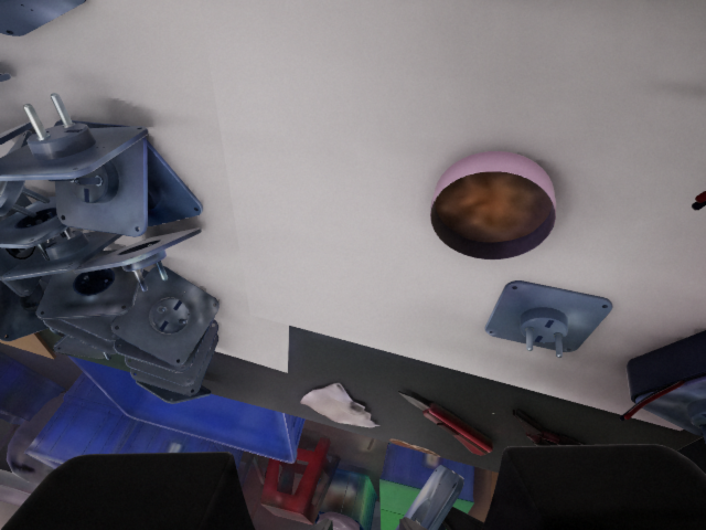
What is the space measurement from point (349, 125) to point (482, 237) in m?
0.098

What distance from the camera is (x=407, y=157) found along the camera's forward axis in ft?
0.736

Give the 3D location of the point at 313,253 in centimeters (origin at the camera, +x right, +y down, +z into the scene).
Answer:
(-2.7, -0.8, 30.3)

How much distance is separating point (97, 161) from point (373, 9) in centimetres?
14.5

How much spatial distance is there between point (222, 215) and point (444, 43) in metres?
0.182

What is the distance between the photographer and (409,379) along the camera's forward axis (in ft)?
1.347

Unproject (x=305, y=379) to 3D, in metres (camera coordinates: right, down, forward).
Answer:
(-0.052, 0.123, 0.471)

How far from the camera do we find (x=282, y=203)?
0.895 ft

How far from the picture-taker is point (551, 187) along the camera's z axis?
0.208m

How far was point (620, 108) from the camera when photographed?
18.1cm

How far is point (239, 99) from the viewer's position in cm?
22.3

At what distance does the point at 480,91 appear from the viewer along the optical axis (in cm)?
19.0

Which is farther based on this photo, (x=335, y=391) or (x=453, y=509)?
(x=335, y=391)

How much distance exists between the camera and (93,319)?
1.149 feet

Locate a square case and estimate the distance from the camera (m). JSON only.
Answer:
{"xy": [669, 361], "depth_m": 0.274}

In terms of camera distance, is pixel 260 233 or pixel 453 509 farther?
pixel 260 233

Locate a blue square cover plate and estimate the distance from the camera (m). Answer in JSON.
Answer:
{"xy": [143, 256], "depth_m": 0.263}

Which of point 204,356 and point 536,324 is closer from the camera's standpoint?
point 536,324

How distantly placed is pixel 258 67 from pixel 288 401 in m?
0.418
